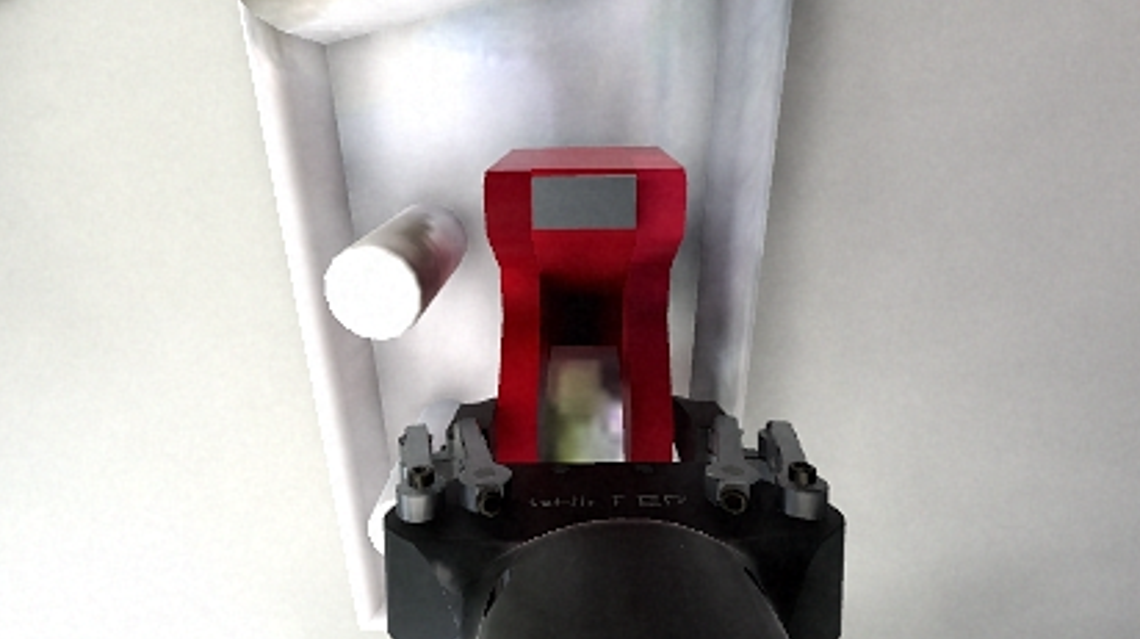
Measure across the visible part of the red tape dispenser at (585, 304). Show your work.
Real span: about 6.0 cm
Edge pixels: (501, 304), (668, 304)
Apparent span = 668 - 501 = 167 px
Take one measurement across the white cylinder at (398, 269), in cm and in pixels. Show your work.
Real span: about 3.4 cm
Edge pixels: (373, 231), (425, 310)
Apparent span = sqrt((425 - 373)^2 + (310 - 231)^2) = 95 px
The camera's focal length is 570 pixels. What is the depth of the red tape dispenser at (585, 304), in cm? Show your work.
Distance from the camera = focal length * real span / apparent span = 570 * 6.0 / 167 = 20.5 cm
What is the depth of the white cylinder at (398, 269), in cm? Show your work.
Distance from the camera = focal length * real span / apparent span = 570 * 3.4 / 95 = 20.4 cm
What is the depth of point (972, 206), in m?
0.247
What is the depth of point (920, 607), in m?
0.320
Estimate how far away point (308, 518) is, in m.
0.336
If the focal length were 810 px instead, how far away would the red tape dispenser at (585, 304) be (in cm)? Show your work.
Distance from the camera = focal length * real span / apparent span = 810 * 6.0 / 167 = 29.1 cm
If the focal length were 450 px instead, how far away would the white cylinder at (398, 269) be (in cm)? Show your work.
Distance from the camera = focal length * real span / apparent span = 450 * 3.4 / 95 = 16.1 cm
